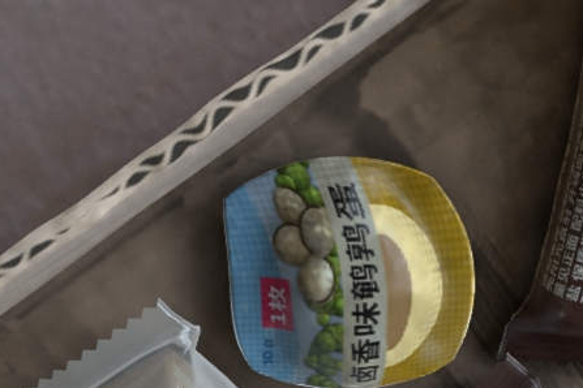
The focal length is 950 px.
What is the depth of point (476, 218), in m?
0.179
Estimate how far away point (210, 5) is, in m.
0.166
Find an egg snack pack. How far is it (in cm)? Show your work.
Location: (338, 254)
Opposite edges: (229, 283), (473, 262)
Apparent size = √((473 − 229)² + (283 − 262)²) = 245 px
True size ≈ 4.4 cm
Depth = focal length × true size / apparent size = 950 × 4.4 / 245 = 17.1 cm
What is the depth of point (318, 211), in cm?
15.9
